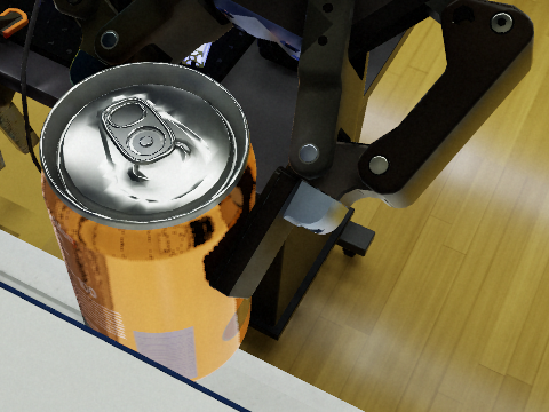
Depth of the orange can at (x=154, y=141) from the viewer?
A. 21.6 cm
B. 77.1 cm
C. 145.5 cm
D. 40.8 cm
A. 21.6 cm
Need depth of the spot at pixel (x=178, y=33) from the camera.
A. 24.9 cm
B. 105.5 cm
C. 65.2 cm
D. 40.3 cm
A. 24.9 cm
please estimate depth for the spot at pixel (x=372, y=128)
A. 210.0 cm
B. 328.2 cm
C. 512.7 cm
A. 210.0 cm
